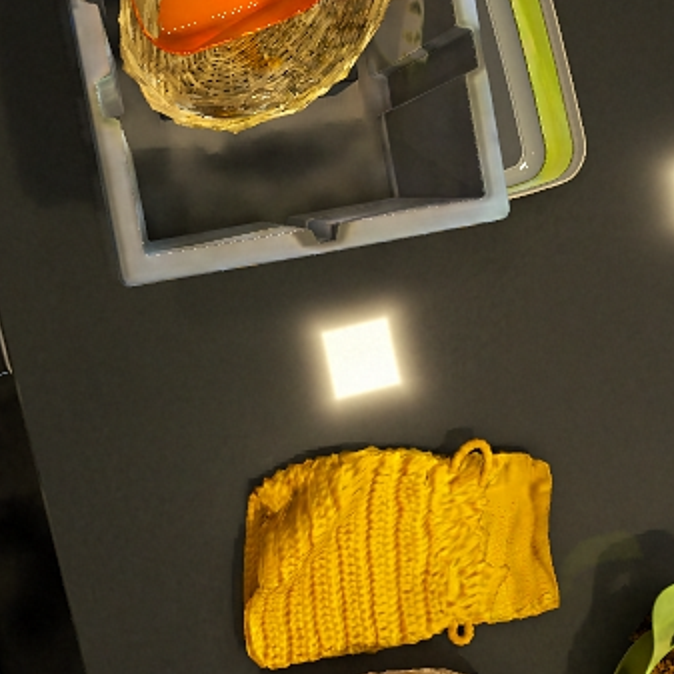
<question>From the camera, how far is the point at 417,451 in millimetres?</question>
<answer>887 millimeters</answer>
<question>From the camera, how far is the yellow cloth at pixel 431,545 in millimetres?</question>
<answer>889 millimeters</answer>
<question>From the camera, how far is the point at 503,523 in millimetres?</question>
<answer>912 millimeters</answer>
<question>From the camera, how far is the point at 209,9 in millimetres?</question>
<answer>751 millimeters</answer>
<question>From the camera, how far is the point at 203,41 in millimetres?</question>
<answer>731 millimeters</answer>
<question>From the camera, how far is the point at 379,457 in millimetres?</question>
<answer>877 millimeters</answer>
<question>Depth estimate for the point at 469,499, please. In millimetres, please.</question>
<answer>896 millimeters</answer>
